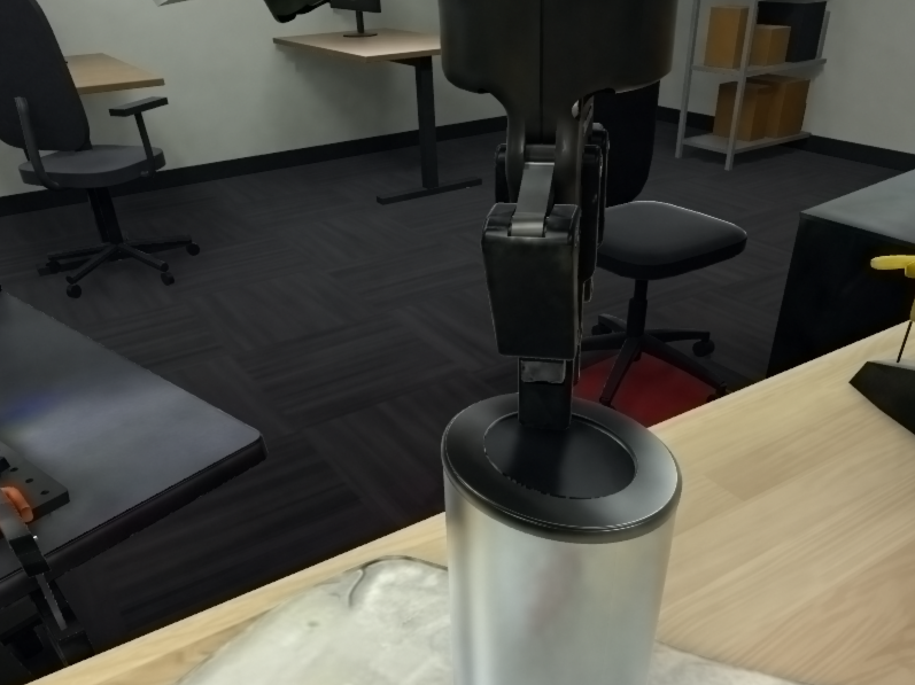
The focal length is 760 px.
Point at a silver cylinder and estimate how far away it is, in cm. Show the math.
Position in the image: (517, 658)
Edge pixels: (451, 621), (651, 656)
Apparent size = sqrt((651 - 451)^2 + (656 - 621)^2) = 203 px
True size: about 8.5 cm
Depth = focal length * true size / apparent size = 760 * 8.5 / 203 = 31.8 cm
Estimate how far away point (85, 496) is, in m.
0.58
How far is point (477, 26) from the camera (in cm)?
22.0
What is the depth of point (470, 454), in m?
0.29
